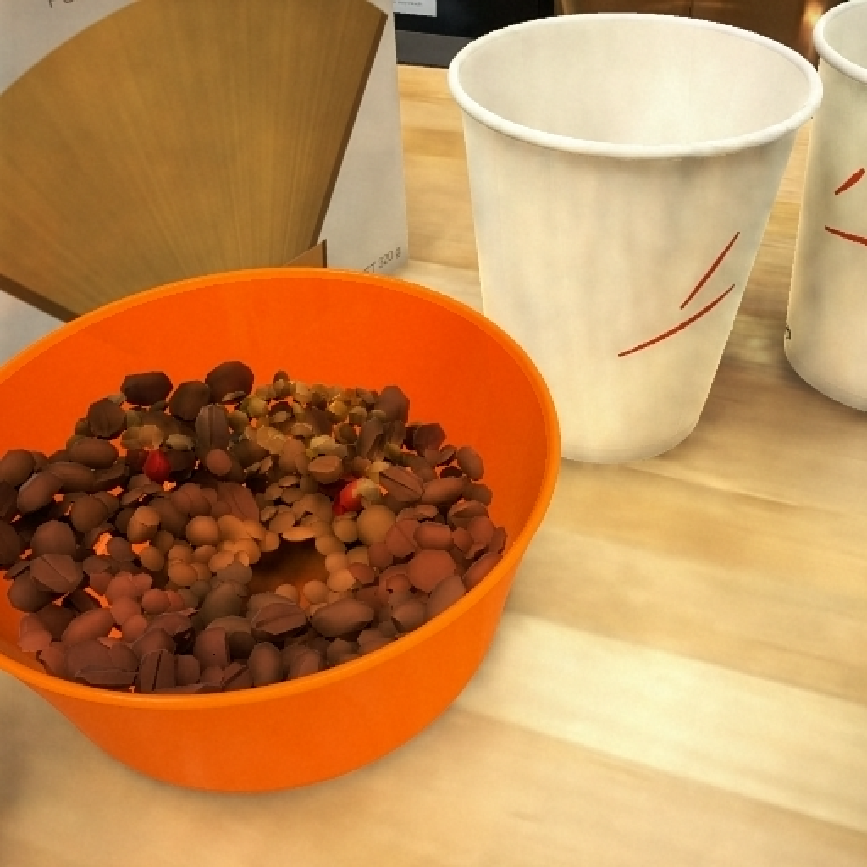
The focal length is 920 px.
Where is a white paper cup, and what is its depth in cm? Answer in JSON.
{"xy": [615, 305], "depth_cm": 19.7}
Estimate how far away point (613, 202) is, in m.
0.179
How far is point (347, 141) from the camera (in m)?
0.267
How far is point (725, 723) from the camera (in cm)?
17.9
